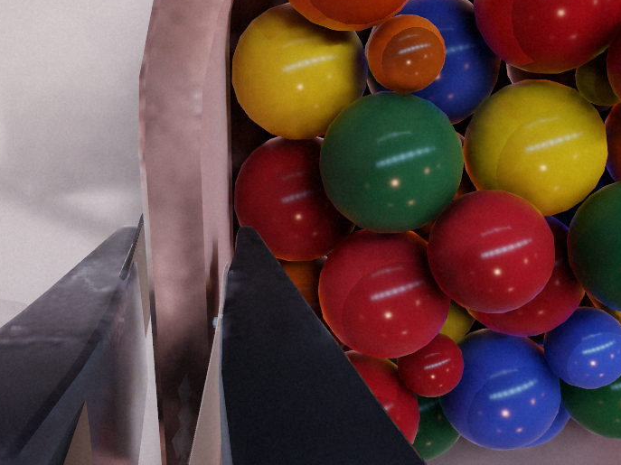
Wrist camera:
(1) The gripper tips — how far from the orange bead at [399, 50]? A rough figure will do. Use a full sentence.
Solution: The orange bead at [399, 50] sits 3cm from the gripper's fingertips.
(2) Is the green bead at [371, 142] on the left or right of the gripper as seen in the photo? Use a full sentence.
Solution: To line up with the green bead at [371, 142], the gripper must shift right.
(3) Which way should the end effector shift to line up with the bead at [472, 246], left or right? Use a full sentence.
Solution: The bead at [472, 246] is positioned to the gripper's right.
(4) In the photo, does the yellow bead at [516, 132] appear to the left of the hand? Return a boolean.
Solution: False
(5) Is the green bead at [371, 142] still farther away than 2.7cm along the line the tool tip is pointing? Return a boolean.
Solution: False
